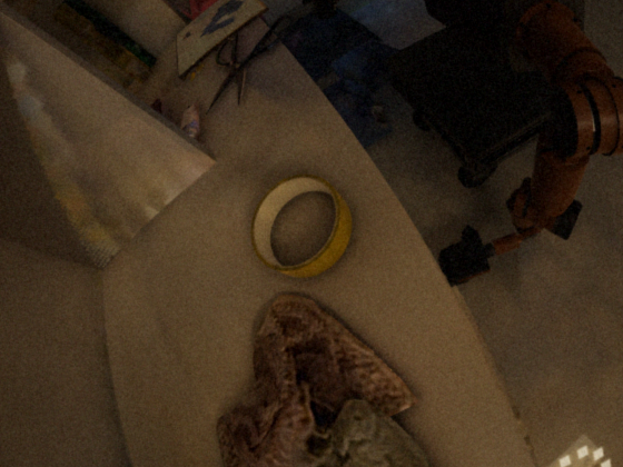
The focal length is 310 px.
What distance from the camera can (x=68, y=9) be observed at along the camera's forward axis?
37.9cm

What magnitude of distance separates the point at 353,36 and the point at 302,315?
201.0 cm

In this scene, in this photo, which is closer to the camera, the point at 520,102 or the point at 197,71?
the point at 197,71

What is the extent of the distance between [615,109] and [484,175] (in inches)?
29.54

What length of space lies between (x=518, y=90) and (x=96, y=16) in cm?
114.3

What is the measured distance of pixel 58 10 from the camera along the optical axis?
0.362 m

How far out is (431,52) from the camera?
92.2 cm

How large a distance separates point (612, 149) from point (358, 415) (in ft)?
1.719

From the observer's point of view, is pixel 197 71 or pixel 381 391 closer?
pixel 381 391

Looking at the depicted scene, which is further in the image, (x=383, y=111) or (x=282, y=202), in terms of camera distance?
(x=383, y=111)

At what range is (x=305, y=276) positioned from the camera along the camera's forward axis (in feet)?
0.792

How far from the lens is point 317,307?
0.744 ft

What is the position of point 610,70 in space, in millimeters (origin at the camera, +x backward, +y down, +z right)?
(-295, -279, 500)

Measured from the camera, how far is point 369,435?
0.525 ft

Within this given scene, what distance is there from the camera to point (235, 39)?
0.435m

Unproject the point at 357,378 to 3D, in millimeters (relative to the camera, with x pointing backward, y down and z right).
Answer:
(-191, 97, 31)

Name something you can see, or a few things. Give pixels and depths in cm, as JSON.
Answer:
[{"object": "pink brown cloth", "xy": [256, 466], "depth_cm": 16.9}, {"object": "yellow tape roll", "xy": [287, 192], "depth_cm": 26.8}, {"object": "metal scissors", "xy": [241, 71], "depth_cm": 38.8}]

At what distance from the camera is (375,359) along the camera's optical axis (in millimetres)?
194
